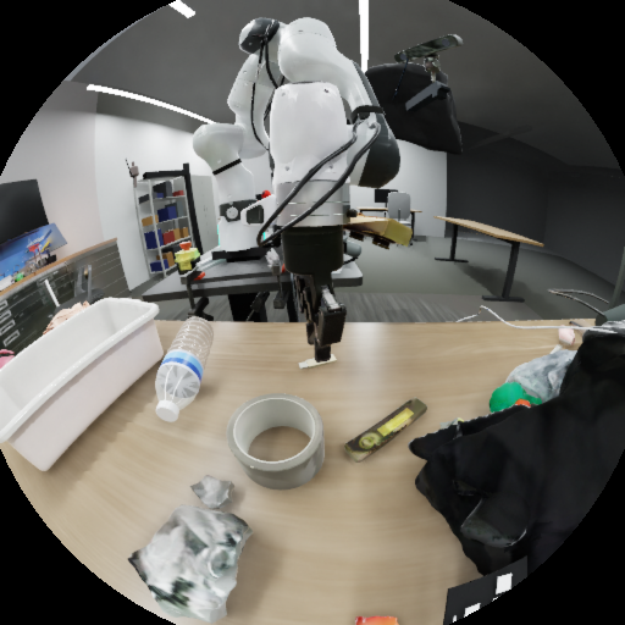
Q1. Tell me the distance from the camera to the white bin @ (86, 371).
A1. ~20.5 centimetres.

Q2. Relative to the camera, is the crumpled silver wrapper @ (210, 547) farther off than the dark flat bar @ (359, 452)? Write 1 for yes and 0 for no.
A2. 0

Q3. In the actual world, pixel (311, 360) is how far from the crumpled silver wrapper @ (210, 547)?
A3. ~27.8 centimetres.

